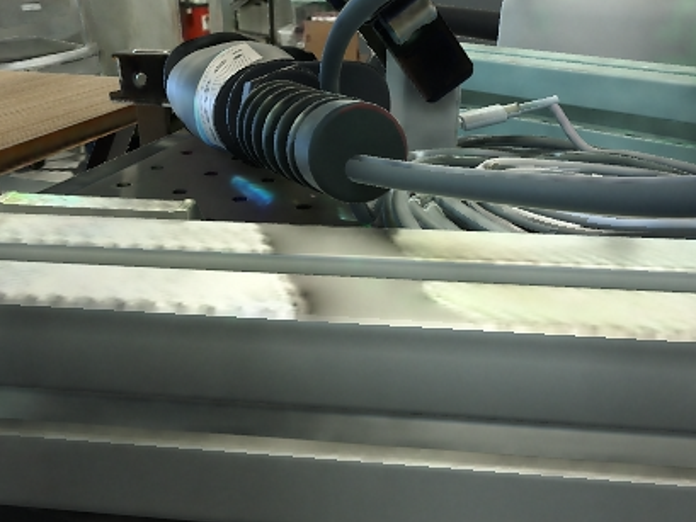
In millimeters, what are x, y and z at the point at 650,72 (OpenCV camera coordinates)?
(122, -76, 316)

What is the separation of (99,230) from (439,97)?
0.172 metres

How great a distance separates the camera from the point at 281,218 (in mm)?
268

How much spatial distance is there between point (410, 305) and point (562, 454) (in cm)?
3.7

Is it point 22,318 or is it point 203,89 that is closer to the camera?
point 22,318

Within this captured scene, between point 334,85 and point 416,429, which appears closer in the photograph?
point 416,429

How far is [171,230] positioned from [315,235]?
0.027 m

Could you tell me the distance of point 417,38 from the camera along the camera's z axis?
0.275m

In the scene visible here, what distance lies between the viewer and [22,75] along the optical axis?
0.636 metres

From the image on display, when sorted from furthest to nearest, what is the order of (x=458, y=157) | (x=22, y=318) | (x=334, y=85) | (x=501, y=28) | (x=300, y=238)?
(x=501, y=28) > (x=458, y=157) > (x=334, y=85) > (x=300, y=238) > (x=22, y=318)

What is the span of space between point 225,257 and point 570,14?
0.312 metres

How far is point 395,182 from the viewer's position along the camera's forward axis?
0.131 metres

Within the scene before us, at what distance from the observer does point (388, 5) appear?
0.255 meters

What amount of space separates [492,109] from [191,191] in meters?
0.122

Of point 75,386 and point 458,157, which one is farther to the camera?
point 458,157

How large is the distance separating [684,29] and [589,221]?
0.228 m

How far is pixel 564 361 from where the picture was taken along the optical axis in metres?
0.110

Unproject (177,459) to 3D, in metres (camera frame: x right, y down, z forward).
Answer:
(-0.027, 0.032, 0.123)

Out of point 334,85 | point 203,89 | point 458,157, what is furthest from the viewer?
point 458,157

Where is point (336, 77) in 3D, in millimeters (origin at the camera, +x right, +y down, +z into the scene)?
(-3, -44, 188)

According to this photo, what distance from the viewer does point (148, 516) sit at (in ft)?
0.422

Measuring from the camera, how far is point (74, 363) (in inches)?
4.66

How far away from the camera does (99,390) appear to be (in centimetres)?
12.0
